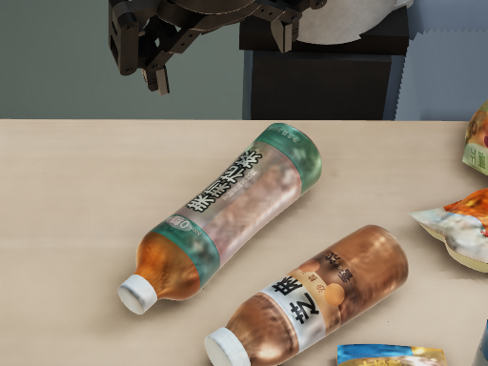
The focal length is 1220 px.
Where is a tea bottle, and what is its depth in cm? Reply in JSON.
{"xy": [166, 262], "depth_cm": 99.0}
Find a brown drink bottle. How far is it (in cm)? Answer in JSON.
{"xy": [267, 314], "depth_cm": 95.8}
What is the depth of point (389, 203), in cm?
111.0
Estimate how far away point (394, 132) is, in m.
1.17
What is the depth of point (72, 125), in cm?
116.4
